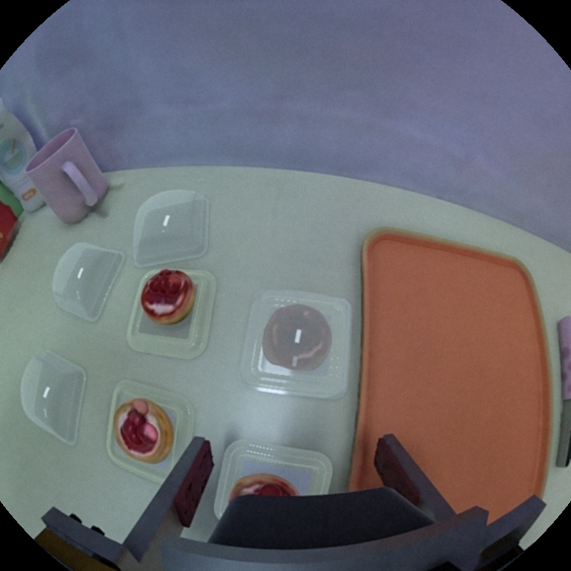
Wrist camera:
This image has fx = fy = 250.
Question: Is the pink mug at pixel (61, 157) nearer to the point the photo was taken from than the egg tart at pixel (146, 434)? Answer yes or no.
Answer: No.

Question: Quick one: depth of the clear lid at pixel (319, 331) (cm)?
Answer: 13.2

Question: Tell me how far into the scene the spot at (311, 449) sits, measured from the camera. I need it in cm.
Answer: 13.3

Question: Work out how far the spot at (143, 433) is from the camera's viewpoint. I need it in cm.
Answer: 11.1

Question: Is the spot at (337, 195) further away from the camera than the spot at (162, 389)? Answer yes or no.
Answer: Yes.

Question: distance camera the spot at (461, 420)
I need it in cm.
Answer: 13.1

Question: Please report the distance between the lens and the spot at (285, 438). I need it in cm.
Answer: 13.6

